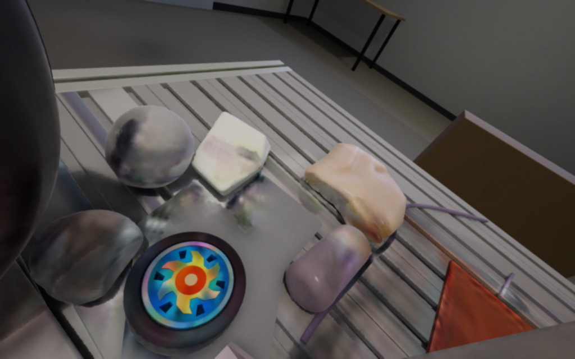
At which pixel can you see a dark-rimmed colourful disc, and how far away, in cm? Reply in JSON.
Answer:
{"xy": [199, 299], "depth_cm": 14.2}

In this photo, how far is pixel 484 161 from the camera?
102.1 cm

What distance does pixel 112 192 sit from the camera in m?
0.199

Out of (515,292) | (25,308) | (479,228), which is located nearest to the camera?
(25,308)

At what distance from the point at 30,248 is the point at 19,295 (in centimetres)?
4.1

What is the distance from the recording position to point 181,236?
0.528ft

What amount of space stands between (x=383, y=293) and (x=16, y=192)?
0.257m

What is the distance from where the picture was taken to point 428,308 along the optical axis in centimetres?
23.5

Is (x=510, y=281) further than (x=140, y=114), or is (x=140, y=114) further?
(x=510, y=281)

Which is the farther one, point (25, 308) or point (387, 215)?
point (387, 215)

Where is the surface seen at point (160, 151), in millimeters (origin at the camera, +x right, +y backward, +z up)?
(-93, -177, 21)

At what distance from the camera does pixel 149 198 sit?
20.7 cm

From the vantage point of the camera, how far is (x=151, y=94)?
0.299m

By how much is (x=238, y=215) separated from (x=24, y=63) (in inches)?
6.73

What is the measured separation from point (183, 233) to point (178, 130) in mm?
80

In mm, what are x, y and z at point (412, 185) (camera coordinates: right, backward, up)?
(198, -381, -9)

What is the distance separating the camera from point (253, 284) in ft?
0.616

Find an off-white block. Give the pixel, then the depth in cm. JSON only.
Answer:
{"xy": [227, 165], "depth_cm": 22.3}

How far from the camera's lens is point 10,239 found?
0.091 m
